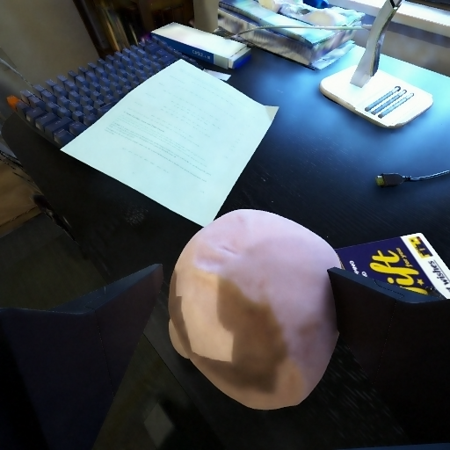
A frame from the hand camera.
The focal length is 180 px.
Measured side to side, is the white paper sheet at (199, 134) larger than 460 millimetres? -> nope
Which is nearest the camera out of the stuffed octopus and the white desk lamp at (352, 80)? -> the stuffed octopus
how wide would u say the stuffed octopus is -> 90 millimetres
